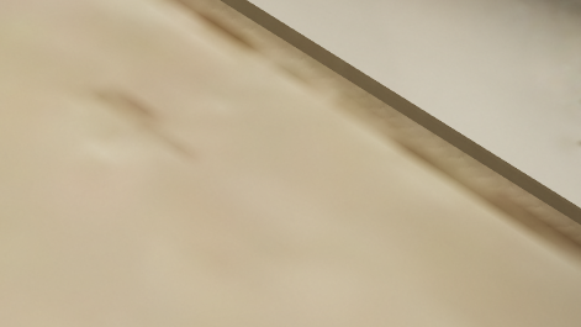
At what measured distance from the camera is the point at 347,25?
0.518m

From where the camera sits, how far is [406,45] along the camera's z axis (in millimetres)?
515

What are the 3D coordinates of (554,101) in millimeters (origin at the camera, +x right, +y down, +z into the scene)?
(31, -7, 506)

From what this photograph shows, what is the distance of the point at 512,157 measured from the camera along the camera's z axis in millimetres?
500

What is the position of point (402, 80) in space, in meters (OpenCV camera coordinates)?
(0.013, -0.010, 0.510)

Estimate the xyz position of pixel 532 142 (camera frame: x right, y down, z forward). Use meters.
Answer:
(0.028, -0.002, 0.501)

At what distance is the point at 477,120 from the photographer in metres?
0.505

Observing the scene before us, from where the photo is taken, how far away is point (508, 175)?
1.641ft

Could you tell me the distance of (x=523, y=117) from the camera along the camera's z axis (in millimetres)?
505

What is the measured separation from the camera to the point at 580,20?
0.517m

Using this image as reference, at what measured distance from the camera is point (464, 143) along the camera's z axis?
504 millimetres

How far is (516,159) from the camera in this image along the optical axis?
49.9 cm
